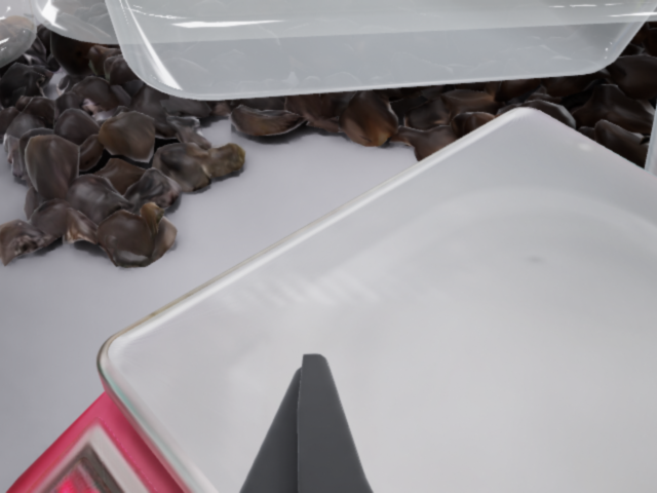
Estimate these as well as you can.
[request] Need depth of the wood ear mushroom at column 72, row 234 from the camera. (in meters) Digits only.
[reply] 0.457
[request] Please tell me the depth of point column 92, row 241 as seen from the camera. (in meters) Digits only.
[reply] 0.452
[request] I want to know how far point column 480, row 161 is from the wood ear mushroom at column 72, row 234. (in meters) Digits only.
[reply] 0.233
[request] Depth to point column 316, row 343, please. (in meters) Digits only.
[reply] 0.282
[request] From where this photo was taken, how far away is point column 480, row 161 (meters)? Digits only.
[reply] 0.349
[request] the depth at point column 66, row 417 (meters)? Digits only.
[reply] 0.387
[request] Where along the depth axis is point column 288, row 392, counting from the camera (meters)? Digits only.
[reply] 0.119
[request] Please tell me the depth of point column 130, row 352 as seen from the camera. (in meters) Digits only.
[reply] 0.279
